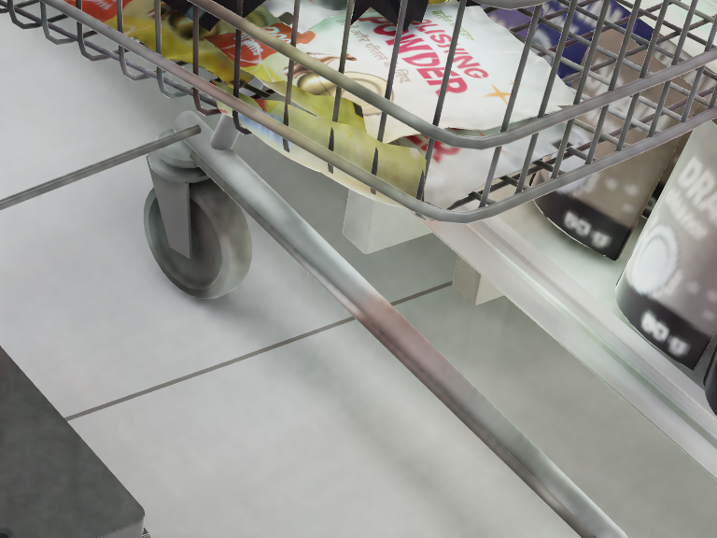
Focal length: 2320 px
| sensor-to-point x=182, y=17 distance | 1.14 meters. |
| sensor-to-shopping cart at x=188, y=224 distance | 1.73 meters. |
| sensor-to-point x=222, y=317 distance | 1.76 meters. |
